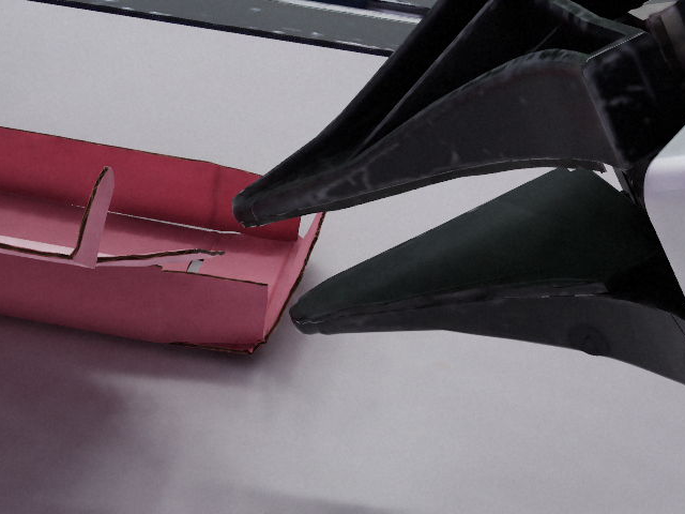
Compute the depth of the point at x=589, y=102 in camera coordinates. [cm] Just the number.
26.3

Estimate the distance from the camera to the point at x=610, y=503. [cm] Just the number.
37.7

How far does the point at x=649, y=58 sit from the point at x=447, y=250? [cm] Just the number.
10.1

how far apart the point at x=610, y=503 and the point at x=393, y=63
[cm] Just the number.
11.9

Please tell me the depth of the point at x=649, y=58 as seen from the camera. [cm] Just the number.
25.9

